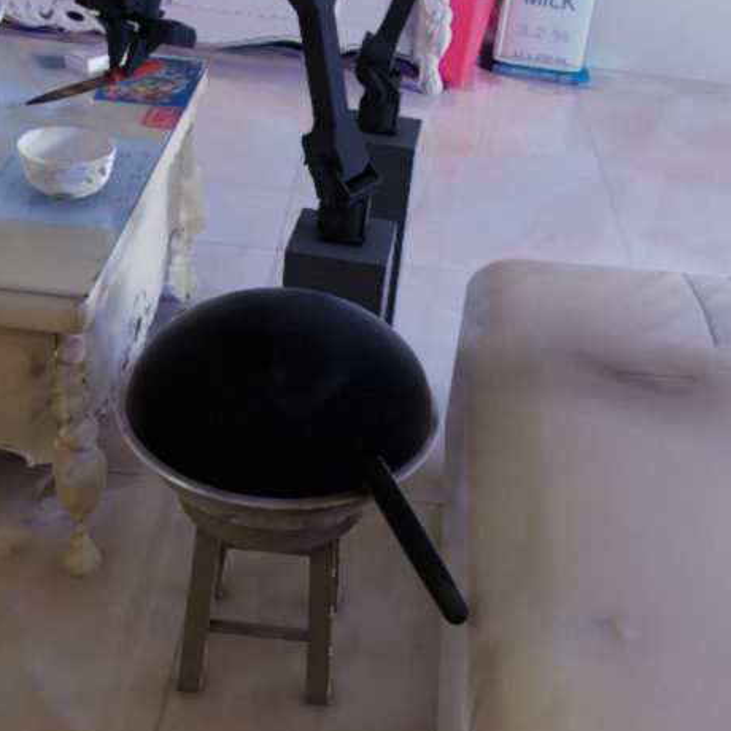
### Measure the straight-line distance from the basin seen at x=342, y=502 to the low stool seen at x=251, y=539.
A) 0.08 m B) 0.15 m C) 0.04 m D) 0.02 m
B

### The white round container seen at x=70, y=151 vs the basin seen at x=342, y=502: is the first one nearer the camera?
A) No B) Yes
A

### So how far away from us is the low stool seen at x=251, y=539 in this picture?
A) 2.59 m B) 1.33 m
B

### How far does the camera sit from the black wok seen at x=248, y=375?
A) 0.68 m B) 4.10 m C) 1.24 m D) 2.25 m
C

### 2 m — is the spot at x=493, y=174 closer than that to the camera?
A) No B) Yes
A

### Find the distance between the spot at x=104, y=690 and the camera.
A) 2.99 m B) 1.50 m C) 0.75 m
B

